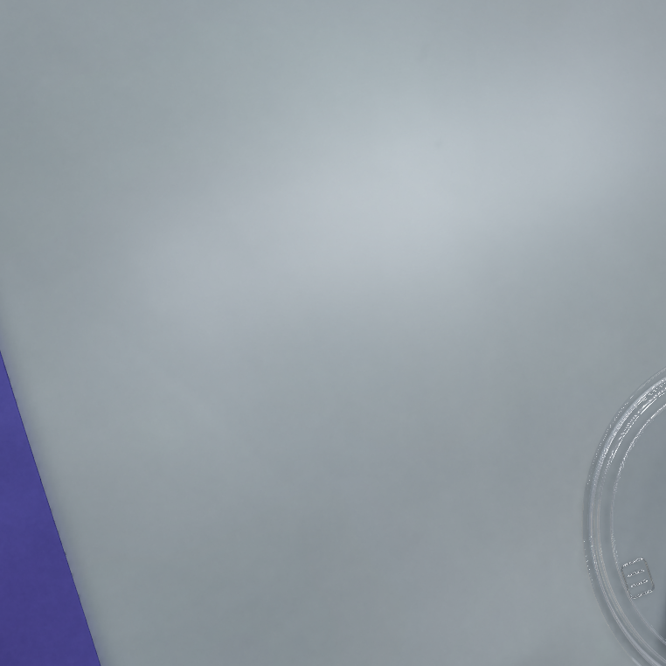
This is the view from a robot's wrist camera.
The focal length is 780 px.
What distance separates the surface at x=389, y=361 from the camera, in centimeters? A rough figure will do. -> Roughly 26 cm from the viewpoint.
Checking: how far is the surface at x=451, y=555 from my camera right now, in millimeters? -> The depth is 259 mm.
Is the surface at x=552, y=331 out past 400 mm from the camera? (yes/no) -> no
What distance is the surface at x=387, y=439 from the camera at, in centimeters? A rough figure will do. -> 26 cm, roughly.
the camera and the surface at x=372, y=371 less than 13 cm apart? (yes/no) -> no
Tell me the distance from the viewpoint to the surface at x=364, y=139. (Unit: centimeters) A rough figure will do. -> Looks like 27 cm.
